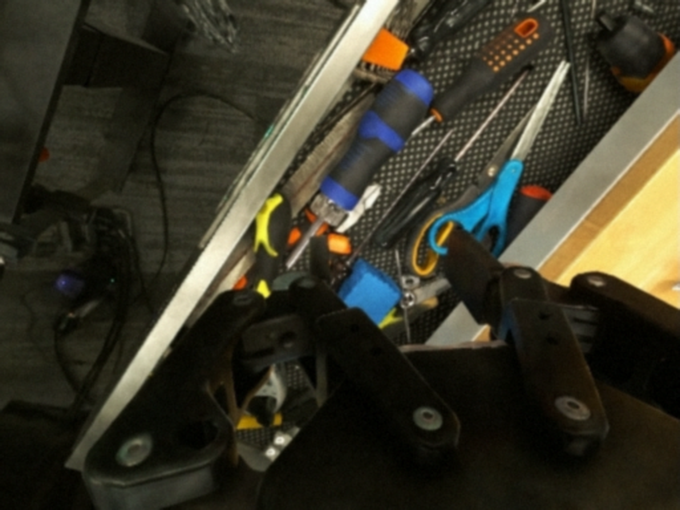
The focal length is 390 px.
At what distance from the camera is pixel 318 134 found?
1.030 feet

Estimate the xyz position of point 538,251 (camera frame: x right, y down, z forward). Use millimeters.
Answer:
(148, -2, 293)

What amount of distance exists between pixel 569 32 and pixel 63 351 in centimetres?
138.5

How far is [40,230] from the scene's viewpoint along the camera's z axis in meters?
0.314

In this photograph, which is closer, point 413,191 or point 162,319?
point 162,319

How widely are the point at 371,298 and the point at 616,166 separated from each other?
8.20 inches

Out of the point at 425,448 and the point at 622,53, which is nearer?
the point at 425,448

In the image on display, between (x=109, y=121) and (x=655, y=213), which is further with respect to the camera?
(x=109, y=121)

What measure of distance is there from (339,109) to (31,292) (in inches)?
45.45

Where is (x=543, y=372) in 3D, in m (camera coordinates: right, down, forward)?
(0.039, 0.023, 0.075)

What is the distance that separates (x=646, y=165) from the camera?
0.259 metres

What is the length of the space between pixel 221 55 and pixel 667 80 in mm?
912

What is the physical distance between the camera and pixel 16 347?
1.125m

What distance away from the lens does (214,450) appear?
2.57 inches

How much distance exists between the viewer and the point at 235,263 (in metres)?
0.331

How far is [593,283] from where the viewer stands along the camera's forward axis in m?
0.113

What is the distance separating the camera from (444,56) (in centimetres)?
31.5
